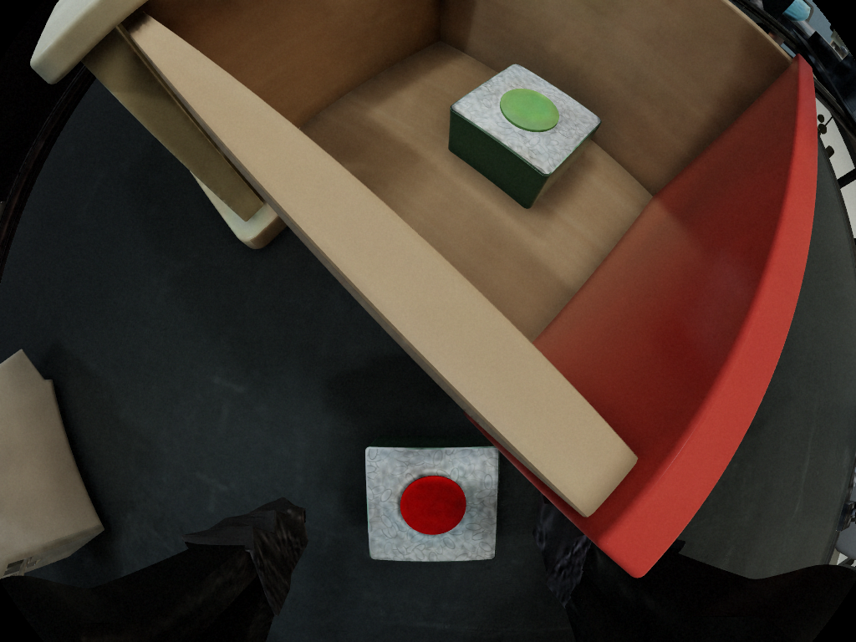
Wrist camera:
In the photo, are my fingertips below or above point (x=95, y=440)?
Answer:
The fingertips appear below point (x=95, y=440) in the photo.
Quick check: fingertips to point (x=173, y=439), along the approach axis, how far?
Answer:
3.1 cm more.
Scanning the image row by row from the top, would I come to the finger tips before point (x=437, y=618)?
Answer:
Yes.
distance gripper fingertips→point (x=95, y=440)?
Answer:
17.1 cm in a straight line.
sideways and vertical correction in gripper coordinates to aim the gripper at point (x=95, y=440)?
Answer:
Go 16.8 cm left and 1.0 cm down.
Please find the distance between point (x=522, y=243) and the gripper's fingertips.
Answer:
The fingertips are 8.8 cm from point (x=522, y=243).
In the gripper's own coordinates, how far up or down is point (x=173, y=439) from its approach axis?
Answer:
Roughly 0.1 cm up.
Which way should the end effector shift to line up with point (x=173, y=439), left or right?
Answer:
The answer is left.
